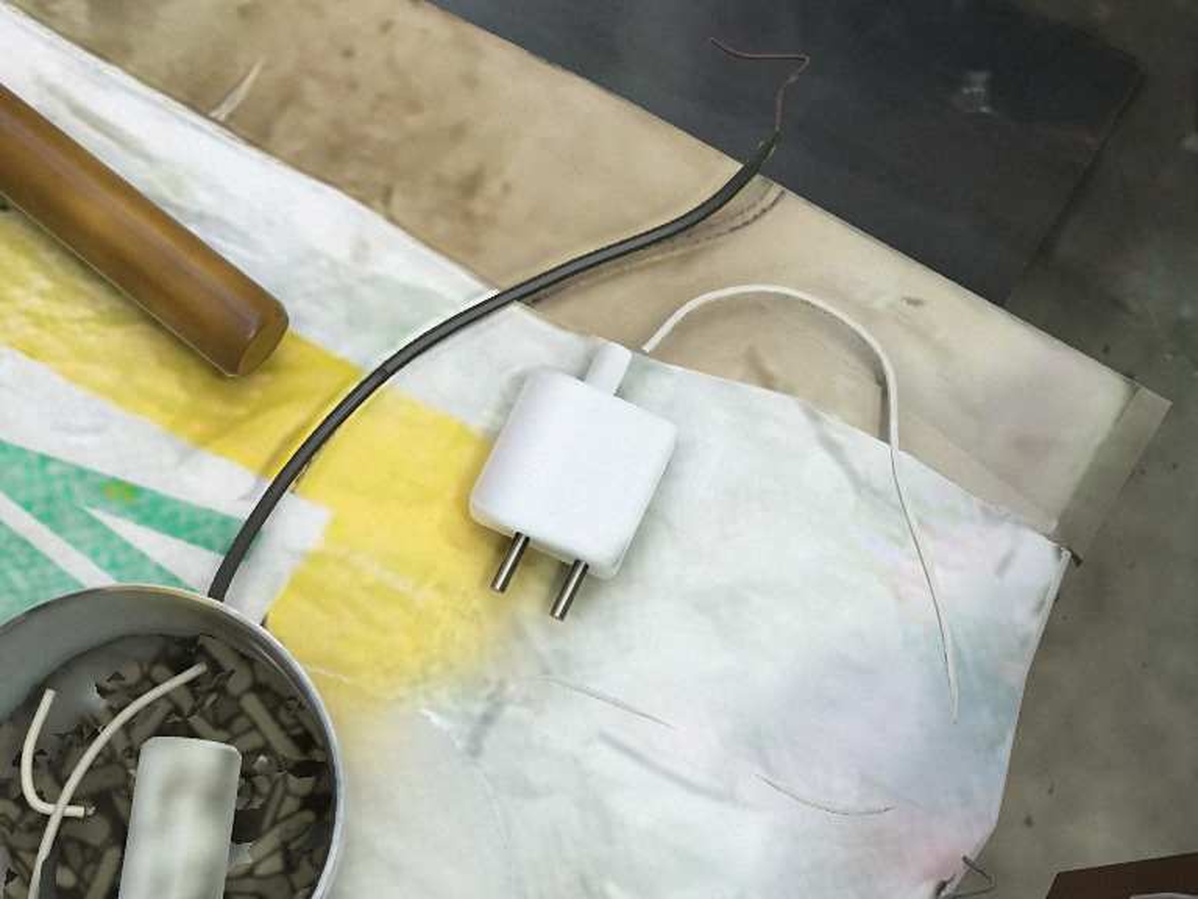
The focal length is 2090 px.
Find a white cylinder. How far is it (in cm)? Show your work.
Location: (183, 863)
Edge pixels: (131, 814), (232, 829)
Apparent size = √((232 - 131)² + (829 - 814)²) = 102 px
Real size ≈ 2.7 cm
Distance from the camera = focal length · real size / apparent size = 2090 · 2.7 / 102 = 55.3 cm
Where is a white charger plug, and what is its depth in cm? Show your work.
Location: (531, 490)
Edge pixels: (497, 438), (644, 510)
Apparent size = √((644 - 497)² + (510 - 438)²) = 164 px
Real size ≈ 4.7 cm
Distance from the camera = focal length · real size / apparent size = 2090 · 4.7 / 164 = 59.9 cm
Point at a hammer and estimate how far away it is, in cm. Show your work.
Location: (239, 320)
Edge pixels: (95, 269), (151, 199)
Apparent size = √((151 - 95)² + (269 - 199)²) = 90 px
Real size ≈ 2.6 cm
Distance from the camera = focal length · real size / apparent size = 2090 · 2.6 / 90 = 60.4 cm
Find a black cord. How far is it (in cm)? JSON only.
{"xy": [214, 592], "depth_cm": 59.9}
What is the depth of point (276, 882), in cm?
57.8
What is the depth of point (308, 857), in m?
0.576
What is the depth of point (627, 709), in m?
0.611
